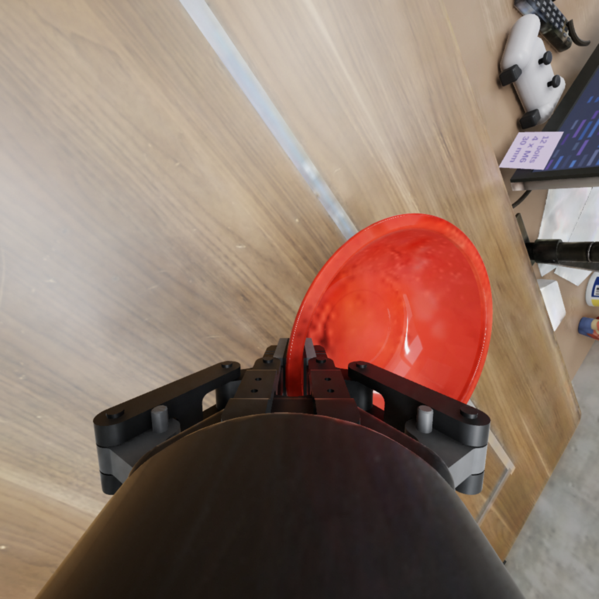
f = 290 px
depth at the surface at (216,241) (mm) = 261
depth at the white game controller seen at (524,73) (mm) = 468
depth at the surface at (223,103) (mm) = 246
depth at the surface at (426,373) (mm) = 234
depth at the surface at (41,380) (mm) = 218
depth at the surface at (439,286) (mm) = 221
